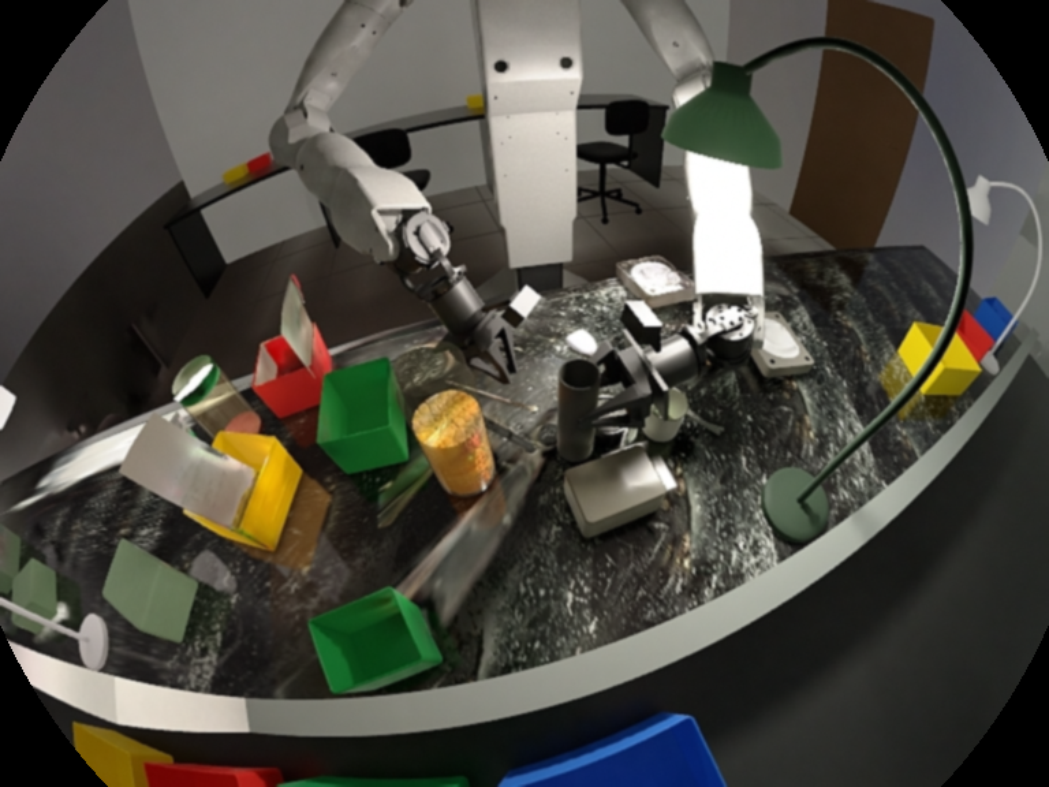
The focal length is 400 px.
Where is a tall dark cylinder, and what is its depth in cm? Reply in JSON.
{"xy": [581, 370], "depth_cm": 44.6}
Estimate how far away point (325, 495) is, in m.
0.51
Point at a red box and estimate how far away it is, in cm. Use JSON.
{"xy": [282, 369], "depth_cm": 65.8}
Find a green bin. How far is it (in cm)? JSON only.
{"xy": [385, 645], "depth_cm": 37.2}
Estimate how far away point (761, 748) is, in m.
0.25
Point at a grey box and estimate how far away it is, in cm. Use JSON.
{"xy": [637, 487], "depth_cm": 43.6}
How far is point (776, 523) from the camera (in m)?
0.42
